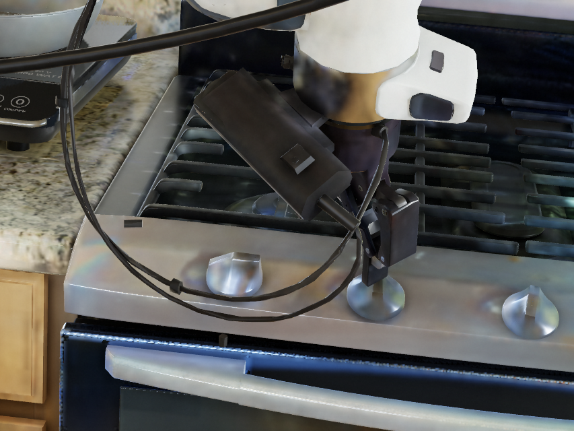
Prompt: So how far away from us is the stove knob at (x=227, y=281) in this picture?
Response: around 1.177 meters

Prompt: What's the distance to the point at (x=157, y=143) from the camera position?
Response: around 1.476 meters

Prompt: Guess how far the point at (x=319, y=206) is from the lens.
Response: around 0.971 meters

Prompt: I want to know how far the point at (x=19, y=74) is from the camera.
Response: around 1.474 meters

